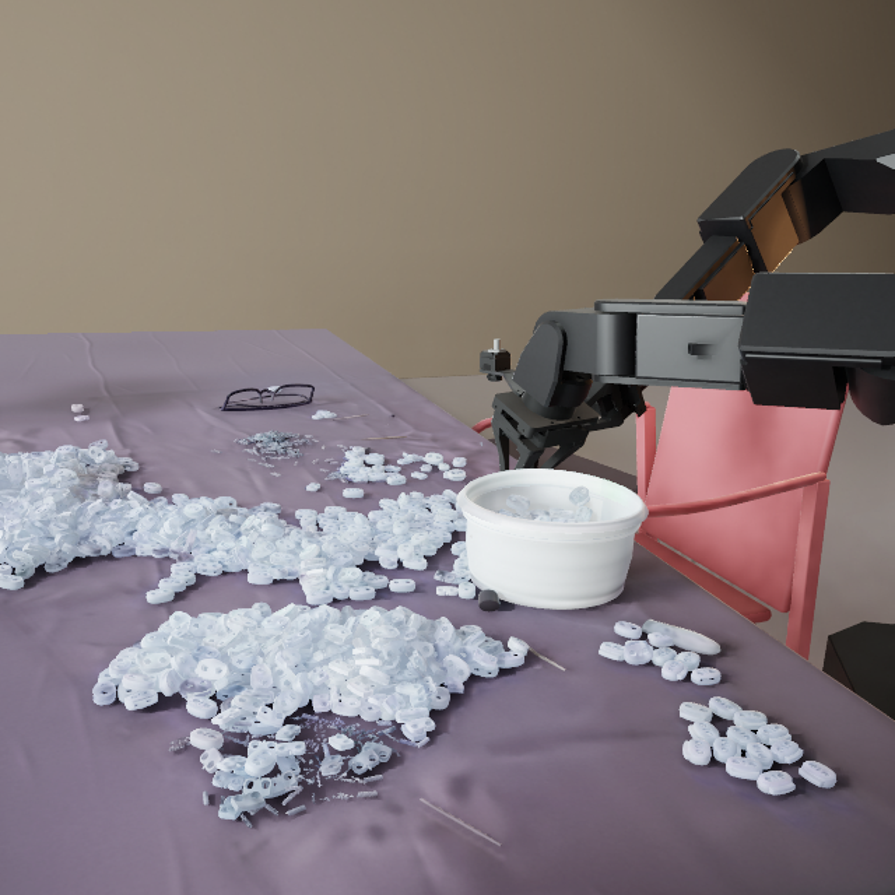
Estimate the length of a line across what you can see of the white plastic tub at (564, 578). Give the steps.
Physical span ≈ 14.6 cm
Edges: (465, 531), (633, 546)
Span in the image = √((633 − 465)² + (546 − 531)²) = 169 px
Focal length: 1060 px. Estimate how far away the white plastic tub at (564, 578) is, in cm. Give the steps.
Depth = focal length × physical span / span in the image = 1060 × 14.6 / 169 = 91.6 cm
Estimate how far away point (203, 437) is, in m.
1.360
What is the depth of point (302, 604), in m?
0.888
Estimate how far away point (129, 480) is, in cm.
117.9
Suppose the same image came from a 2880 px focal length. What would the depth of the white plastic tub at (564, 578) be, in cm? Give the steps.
Depth = focal length × physical span / span in the image = 2880 × 14.6 / 169 = 248.8 cm
